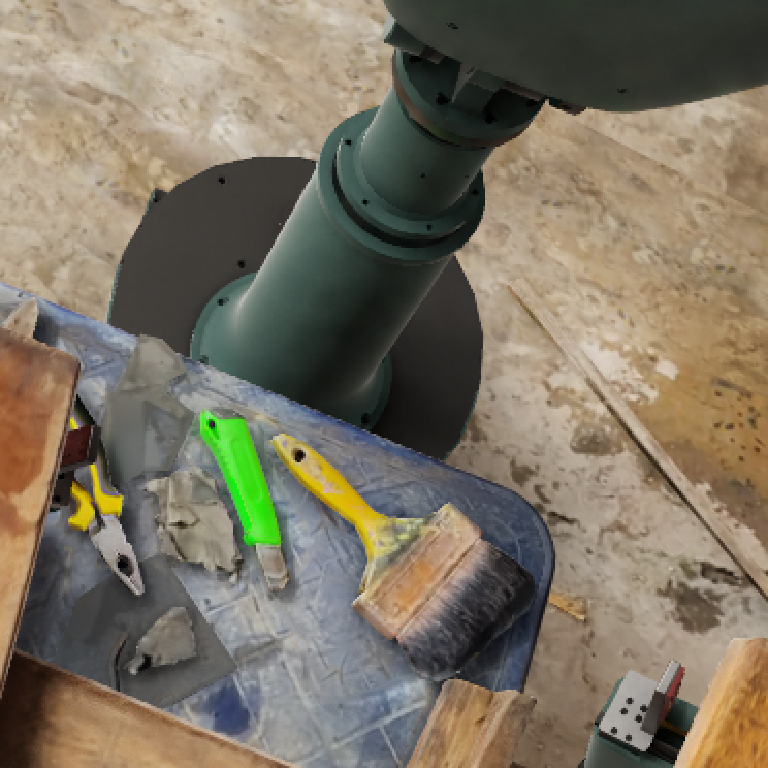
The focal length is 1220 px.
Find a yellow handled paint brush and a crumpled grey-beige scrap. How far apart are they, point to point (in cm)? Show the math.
Yellow handled paint brush: at (407, 589), depth ≈ 95.5 cm
Crumpled grey-beige scrap: at (193, 500), depth ≈ 96.2 cm
Gap in the image plane ≈ 18.2 cm
Depth gap = 96.2 - 95.5 = 0.7 cm
Distance = sqrt(gap in the image plane^2 + depth gap^2) = sqrt(18.2^2 + 0.7^2) = 18.2 cm
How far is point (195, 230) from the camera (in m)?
1.523
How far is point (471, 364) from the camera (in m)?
1.541
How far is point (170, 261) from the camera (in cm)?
150.2
